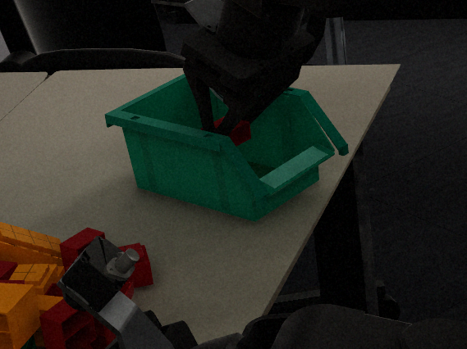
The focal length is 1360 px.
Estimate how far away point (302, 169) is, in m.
1.131
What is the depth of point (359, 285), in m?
1.422
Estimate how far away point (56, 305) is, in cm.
94.0
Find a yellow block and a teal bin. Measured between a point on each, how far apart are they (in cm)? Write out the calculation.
Yellow block: at (9, 317), depth ≈ 90.9 cm
Teal bin: at (270, 156), depth ≈ 121.1 cm
Gap across the image ≈ 21.1 cm
Depth gap = 121.1 - 90.9 = 30.2 cm
Total distance = sqrt(gap across the image^2 + depth gap^2) = sqrt(21.1^2 + 30.2^2) = 36.8 cm
